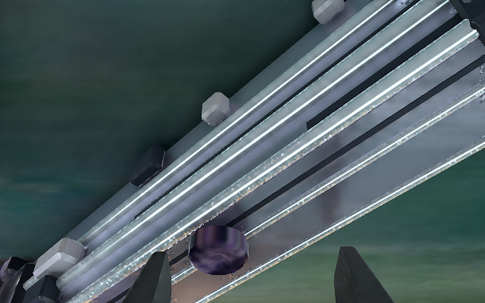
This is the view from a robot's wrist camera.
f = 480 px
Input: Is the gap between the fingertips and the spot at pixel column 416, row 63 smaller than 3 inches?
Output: Yes.
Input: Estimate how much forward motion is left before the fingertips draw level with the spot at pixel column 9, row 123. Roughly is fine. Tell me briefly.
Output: 2 inches.
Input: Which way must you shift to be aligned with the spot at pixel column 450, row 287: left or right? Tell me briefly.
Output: Looks like right.
